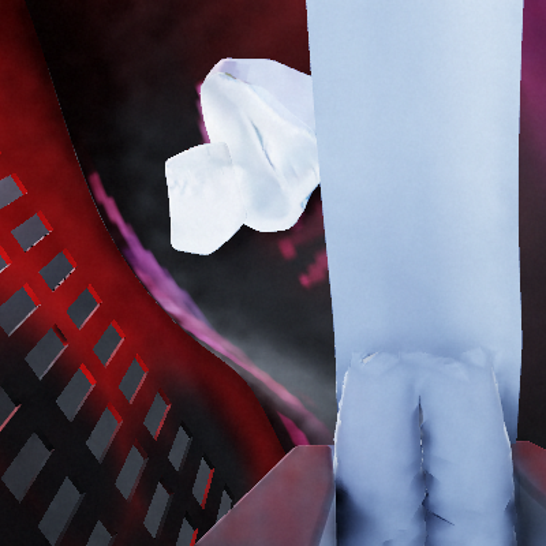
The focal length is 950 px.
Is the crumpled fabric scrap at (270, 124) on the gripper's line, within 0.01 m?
No.
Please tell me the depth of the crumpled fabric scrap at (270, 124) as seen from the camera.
0.383 m.
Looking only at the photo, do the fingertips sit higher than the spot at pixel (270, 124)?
No.
